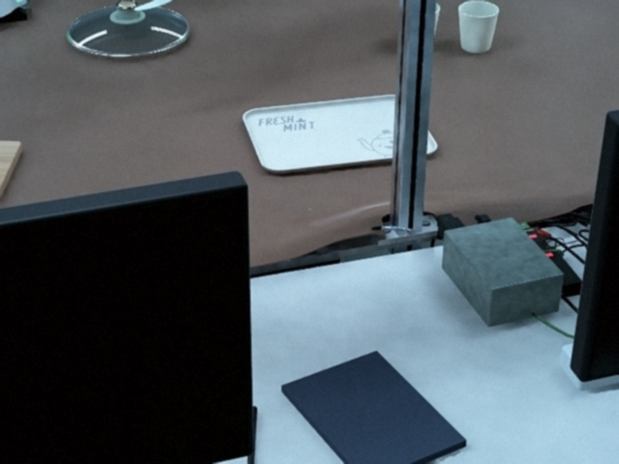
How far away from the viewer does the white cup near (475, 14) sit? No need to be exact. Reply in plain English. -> Looks like 2.6 m.
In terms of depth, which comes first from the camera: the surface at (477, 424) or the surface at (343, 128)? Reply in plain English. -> That's the surface at (477, 424).
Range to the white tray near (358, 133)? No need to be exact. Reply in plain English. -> 2.3 m.
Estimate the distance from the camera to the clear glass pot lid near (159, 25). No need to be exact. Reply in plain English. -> Around 2.6 m.
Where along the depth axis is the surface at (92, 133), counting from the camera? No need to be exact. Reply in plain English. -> Close to 2.3 m.
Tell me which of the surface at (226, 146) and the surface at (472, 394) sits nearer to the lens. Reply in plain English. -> Going with the surface at (472, 394).
